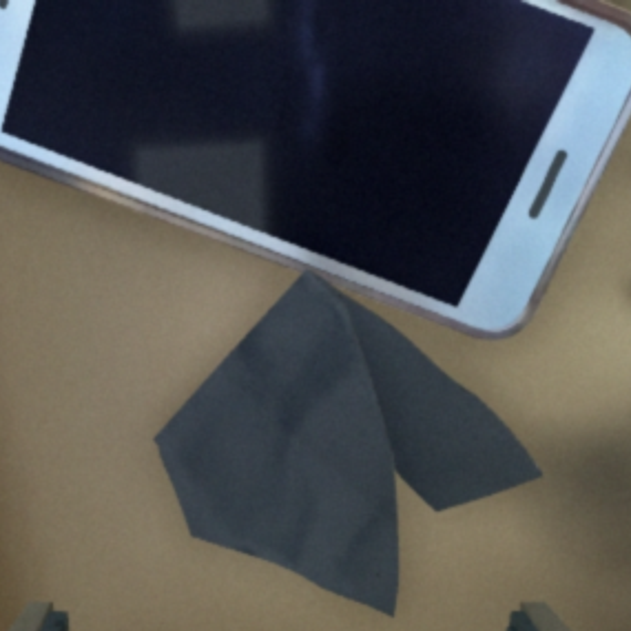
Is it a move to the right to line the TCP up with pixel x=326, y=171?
Yep
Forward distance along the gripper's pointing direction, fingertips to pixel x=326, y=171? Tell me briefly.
5.6 centimeters or so.
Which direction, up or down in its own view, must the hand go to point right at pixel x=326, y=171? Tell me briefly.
Camera frame says up.
